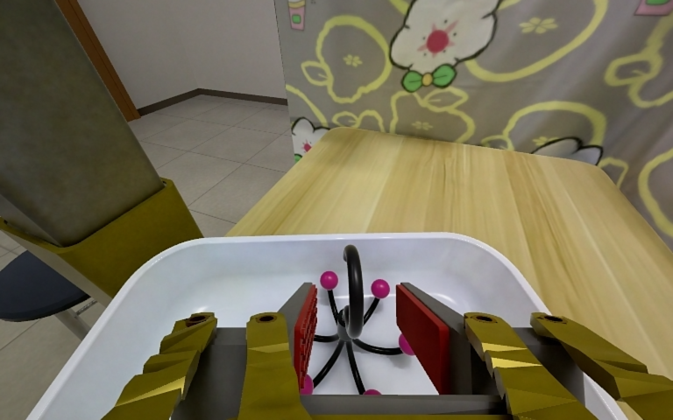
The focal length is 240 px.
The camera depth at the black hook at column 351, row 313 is 0.134 m.
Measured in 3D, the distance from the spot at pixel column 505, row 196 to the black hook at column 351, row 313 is 0.417 m.
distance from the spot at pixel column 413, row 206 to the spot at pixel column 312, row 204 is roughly 0.171 m
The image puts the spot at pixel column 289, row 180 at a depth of 0.461 m.
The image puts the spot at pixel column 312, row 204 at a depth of 0.407 m.
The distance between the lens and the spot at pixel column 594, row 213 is 0.386 m.
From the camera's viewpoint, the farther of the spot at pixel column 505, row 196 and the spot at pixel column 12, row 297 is the spot at pixel column 12, row 297.
